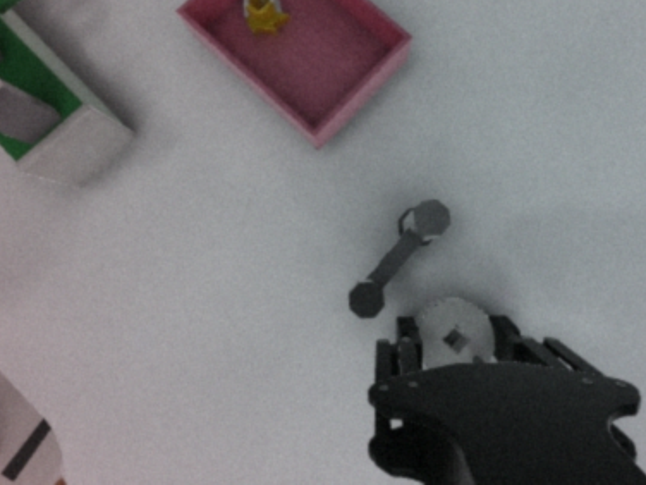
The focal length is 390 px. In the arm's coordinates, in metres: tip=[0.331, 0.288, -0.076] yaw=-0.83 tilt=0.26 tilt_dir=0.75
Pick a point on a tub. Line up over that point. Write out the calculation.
Tub: pixel (296, 67)
Where the gripper would land: (449, 331)
Error right in the picture: about -0.080 m
Error up in the picture: about 0.146 m
Picture right, in the arm's axes = (cos(yaw), sin(yaw)) = (cos(-0.83), sin(-0.83)) = (0.675, -0.738)
Picture up, in the arm's axes = (-sin(yaw), cos(yaw)) = (0.738, 0.675)
Move = error right * picture right + error up * picture up = -0.080 * (0.675, -0.738) + 0.146 * (0.738, 0.675) = (0.054, 0.158) m
Goal = tip + move = (0.331, 0.288) + (0.054, 0.158) = (0.385, 0.446) m
Length of the move = sqrt(0.054^2 + 0.158^2) = 0.167 m
Lined up before moving (within 0.02 m)? 0.167 >= 0.02, so no
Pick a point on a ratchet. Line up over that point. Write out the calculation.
Ratchet: pixel (268, 21)
Where the gripper would land: (449, 331)
Error right in the picture: about -0.095 m
Error up in the picture: about 0.172 m
Picture right, in the arm's axes = (cos(yaw), sin(yaw)) = (cos(-0.83), sin(-0.83)) = (0.675, -0.738)
Picture up, in the arm's axes = (-sin(yaw), cos(yaw)) = (0.738, 0.675)
Move = error right * picture right + error up * picture up = -0.095 * (0.675, -0.738) + 0.172 * (0.738, 0.675) = (0.063, 0.186) m
Goal = tip + move = (0.331, 0.288) + (0.063, 0.186) = (0.394, 0.474) m
Length of the move = sqrt(0.063^2 + 0.186^2) = 0.196 m
Lined up before moving (within 0.02 m)? 0.196 >= 0.02, so no
